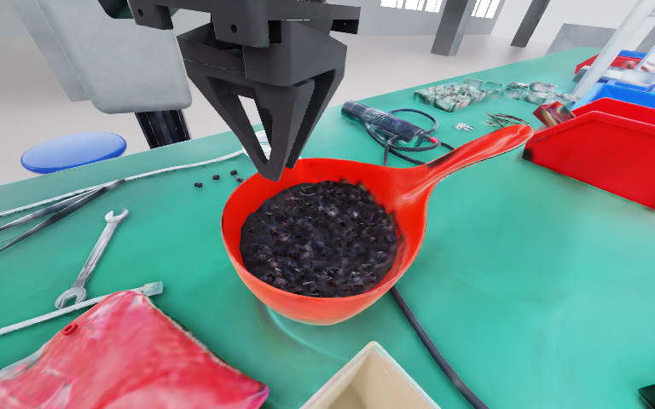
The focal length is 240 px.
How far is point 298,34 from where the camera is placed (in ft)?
0.305

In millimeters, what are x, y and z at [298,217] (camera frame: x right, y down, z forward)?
(-28, 13, 234)

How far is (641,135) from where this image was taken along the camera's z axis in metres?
0.369

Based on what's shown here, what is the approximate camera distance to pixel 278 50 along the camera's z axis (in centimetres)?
8.8

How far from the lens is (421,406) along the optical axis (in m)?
0.113

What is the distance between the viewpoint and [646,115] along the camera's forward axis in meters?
0.439

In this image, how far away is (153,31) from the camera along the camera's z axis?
410mm

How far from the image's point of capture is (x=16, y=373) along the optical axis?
0.519 ft

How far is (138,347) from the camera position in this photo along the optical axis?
152mm

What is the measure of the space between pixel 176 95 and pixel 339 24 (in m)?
0.472

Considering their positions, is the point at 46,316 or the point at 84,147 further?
the point at 84,147

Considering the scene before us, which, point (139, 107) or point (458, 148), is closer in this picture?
point (458, 148)

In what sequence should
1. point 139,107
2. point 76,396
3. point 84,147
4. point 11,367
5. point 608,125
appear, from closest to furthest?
point 76,396 → point 11,367 → point 608,125 → point 139,107 → point 84,147

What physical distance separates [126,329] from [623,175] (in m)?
0.698

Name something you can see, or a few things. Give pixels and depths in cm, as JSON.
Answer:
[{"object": "black electric screwdriver", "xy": [375, 117], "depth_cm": 50.3}, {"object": "silver wrench", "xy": [112, 221], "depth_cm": 27.0}, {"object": "clear plastic blocks", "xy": [543, 97], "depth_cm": 82.5}, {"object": "orange scoop", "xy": [418, 183], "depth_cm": 22.7}]

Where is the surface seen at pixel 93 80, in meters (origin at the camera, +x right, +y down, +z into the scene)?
(-0.412, -0.218, 0.414)

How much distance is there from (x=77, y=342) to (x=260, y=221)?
14.5 cm

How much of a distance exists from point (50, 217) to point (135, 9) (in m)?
0.302
